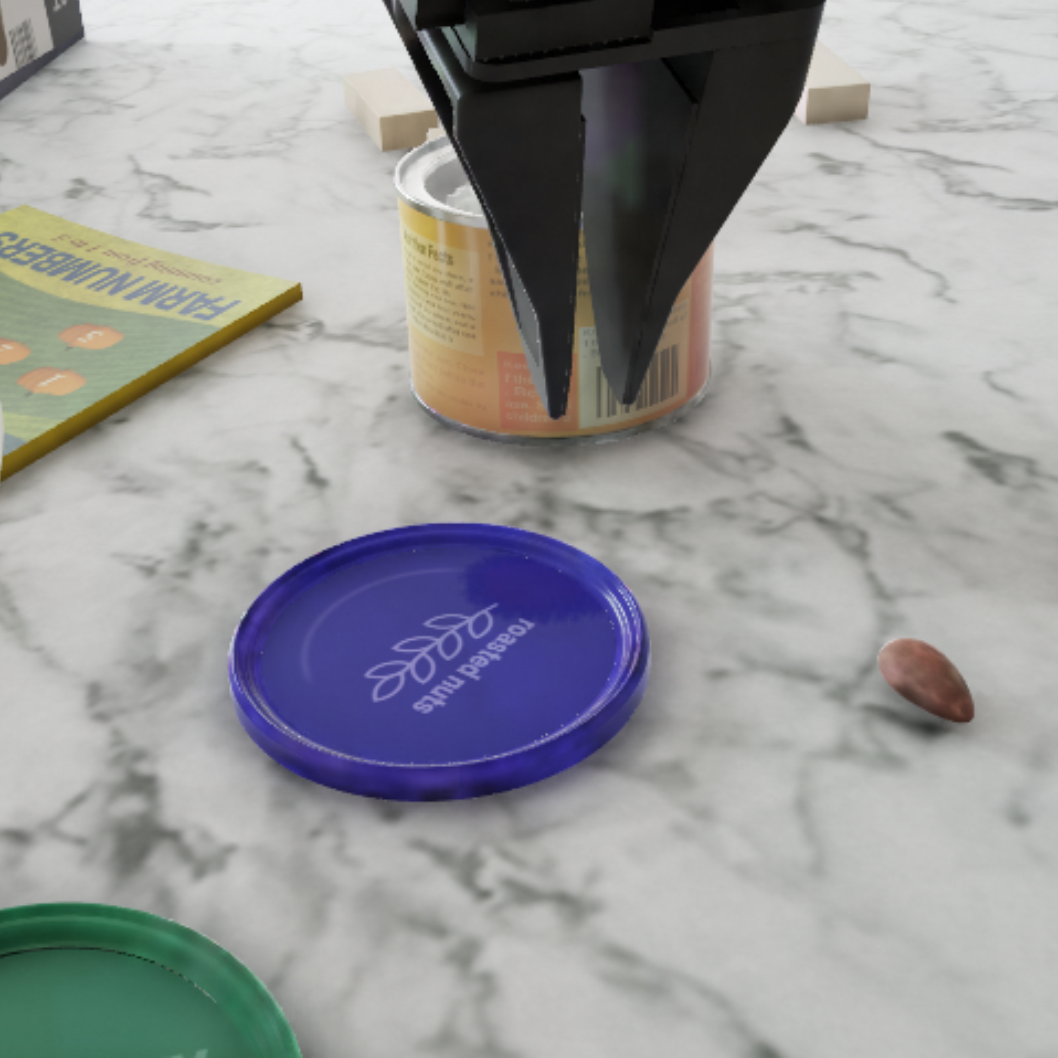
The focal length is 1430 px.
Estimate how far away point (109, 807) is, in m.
0.27
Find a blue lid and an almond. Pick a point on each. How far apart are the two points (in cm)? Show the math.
Blue lid: at (350, 621), depth ≈ 30.8 cm
Almond: at (913, 668), depth ≈ 27.2 cm
Difference in the image plane ≈ 10.7 cm
Depth difference = 30.8 - 27.2 = 3.6 cm
Straight-line distance = √(difference in the image plane² + depth difference²) = √(10.7² + 3.6²) = 11.3 cm
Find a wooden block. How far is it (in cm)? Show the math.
Location: (407, 124)
Opposite edges: (362, 127), (412, 85)
Apparent size = √((412 - 362)² + (127 - 85)²) = 65 px
True size ≈ 2.8 cm
Distance = focal length × true size / apparent size = 1430 × 2.8 / 65 = 61.6 cm
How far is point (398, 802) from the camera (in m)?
0.27
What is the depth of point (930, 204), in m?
0.49
